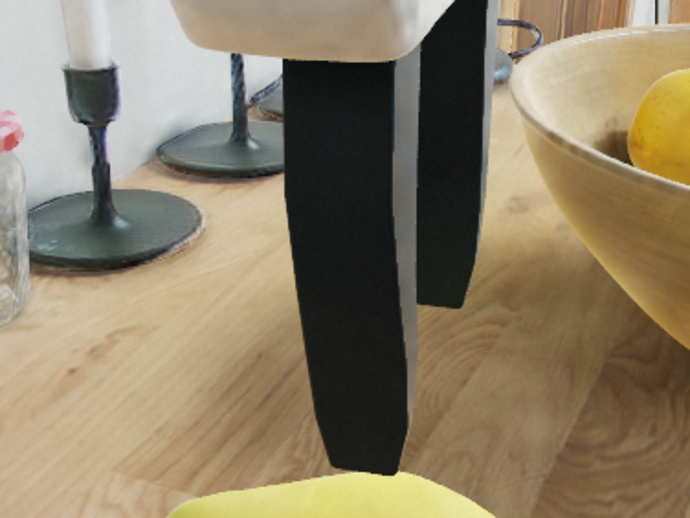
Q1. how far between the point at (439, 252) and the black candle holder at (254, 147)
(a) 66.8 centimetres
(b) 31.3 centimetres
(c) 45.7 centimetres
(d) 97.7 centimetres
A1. (c) 45.7 centimetres

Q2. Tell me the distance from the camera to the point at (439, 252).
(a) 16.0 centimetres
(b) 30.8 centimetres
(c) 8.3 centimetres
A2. (b) 30.8 centimetres

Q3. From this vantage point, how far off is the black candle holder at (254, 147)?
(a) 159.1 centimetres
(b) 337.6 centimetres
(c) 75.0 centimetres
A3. (c) 75.0 centimetres

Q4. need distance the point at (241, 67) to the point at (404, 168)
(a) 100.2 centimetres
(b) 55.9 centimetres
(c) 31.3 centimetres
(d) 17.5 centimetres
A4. (b) 55.9 centimetres

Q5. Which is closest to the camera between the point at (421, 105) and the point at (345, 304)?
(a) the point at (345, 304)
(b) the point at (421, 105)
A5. (a) the point at (345, 304)

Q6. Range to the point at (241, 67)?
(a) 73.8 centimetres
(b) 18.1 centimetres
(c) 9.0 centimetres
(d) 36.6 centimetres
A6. (a) 73.8 centimetres

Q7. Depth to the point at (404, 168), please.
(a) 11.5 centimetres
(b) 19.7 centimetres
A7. (b) 19.7 centimetres

